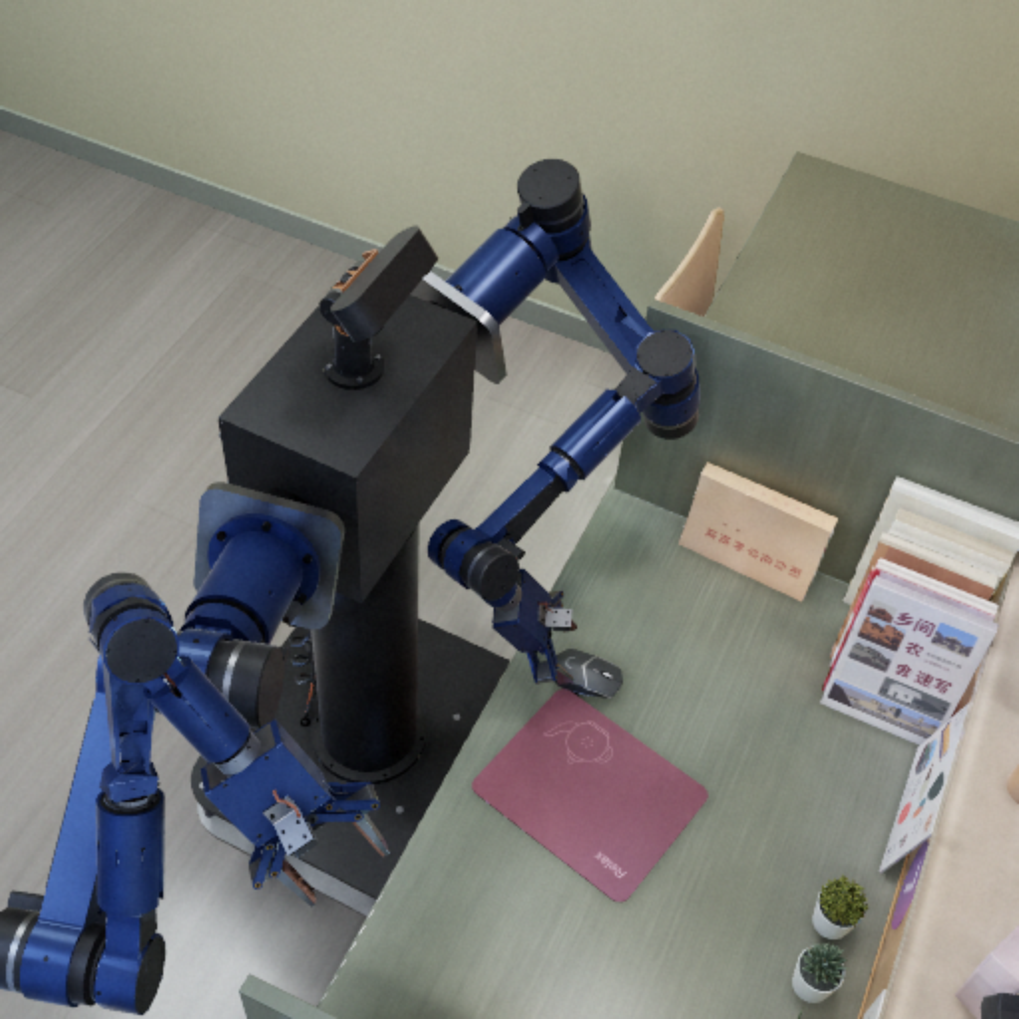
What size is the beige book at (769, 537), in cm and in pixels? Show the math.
Physical span ≈ 20.9 cm
Edge pixels: (692, 504), (821, 560)
Apparent span = √((821 - 692)² + (560 - 504)²) = 141 px
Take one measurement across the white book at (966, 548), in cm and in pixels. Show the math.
Physical span ≈ 16.2 cm
Edge pixels: (897, 511), (1006, 570)
Apparent span = √((1006 - 897)² + (570 - 511)²) = 124 px
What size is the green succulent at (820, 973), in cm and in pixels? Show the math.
Physical span ≈ 6.4 cm
Edge pixels: (794, 973), (845, 973)
Apparent span = 845 - 794 = 51 px
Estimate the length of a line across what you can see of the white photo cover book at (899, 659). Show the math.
Physical span ≈ 16.7 cm
Edge pixels: (847, 636), (964, 688)
Apparent span = √((964 - 847)² + (688 - 636)²) = 128 px
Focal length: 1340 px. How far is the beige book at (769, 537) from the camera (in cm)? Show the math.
Distance = focal length × physical span / apparent span = 1340 × 20.9 / 141 = 198.6 cm
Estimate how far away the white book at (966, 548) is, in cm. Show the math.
Distance = focal length × physical span / apparent span = 1340 × 16.2 / 124 = 175.1 cm
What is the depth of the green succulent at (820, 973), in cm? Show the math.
Distance = focal length × physical span / apparent span = 1340 × 6.4 / 51 = 168.2 cm
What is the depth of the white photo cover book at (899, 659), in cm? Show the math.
Distance = focal length × physical span / apparent span = 1340 × 16.7 / 128 = 174.8 cm
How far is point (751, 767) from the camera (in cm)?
185.3
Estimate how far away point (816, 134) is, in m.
2.701
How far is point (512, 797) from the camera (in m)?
1.800
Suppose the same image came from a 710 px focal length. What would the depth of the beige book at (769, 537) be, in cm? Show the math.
Distance = focal length × physical span / apparent span = 710 × 20.9 / 141 = 105.2 cm
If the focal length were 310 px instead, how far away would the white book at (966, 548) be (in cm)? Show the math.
Distance = focal length × physical span / apparent span = 310 × 16.2 / 124 = 40.5 cm
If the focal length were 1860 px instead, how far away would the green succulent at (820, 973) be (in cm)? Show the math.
Distance = focal length × physical span / apparent span = 1860 × 6.4 / 51 = 233.4 cm
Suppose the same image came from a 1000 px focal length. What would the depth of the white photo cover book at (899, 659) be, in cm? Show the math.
Distance = focal length × physical span / apparent span = 1000 × 16.7 / 128 = 130.5 cm
